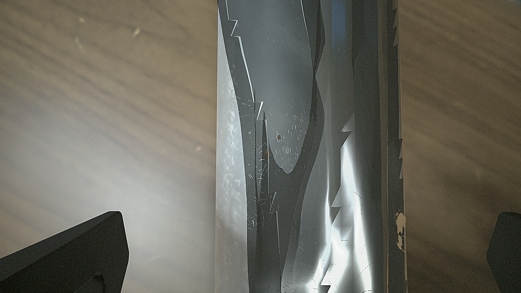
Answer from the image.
Q1. As the gripper's camera sees it, which way, up or down, to aim at the spot at x=414, y=287?
A1. down

Q2. Relative to my fingertips, how far to the side is the spot at x=456, y=49?
A2. 67 mm to the right

Q3. left/right distance from the fingertips to the spot at x=414, y=287
A3. 47 mm to the right

Q4. in gripper-cam coordinates, is the spot at x=456, y=49 an up move or a down move?
A4. up

